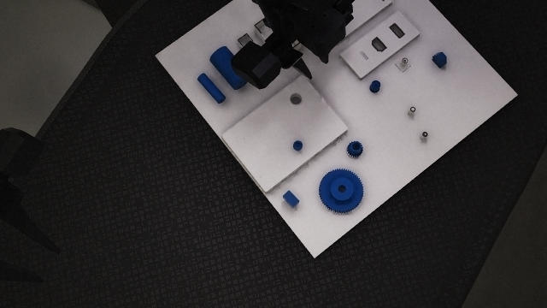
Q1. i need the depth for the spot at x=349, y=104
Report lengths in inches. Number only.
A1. 33.6

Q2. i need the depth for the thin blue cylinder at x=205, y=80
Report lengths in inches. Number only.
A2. 33.5

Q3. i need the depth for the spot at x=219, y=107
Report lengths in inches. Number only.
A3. 33.7

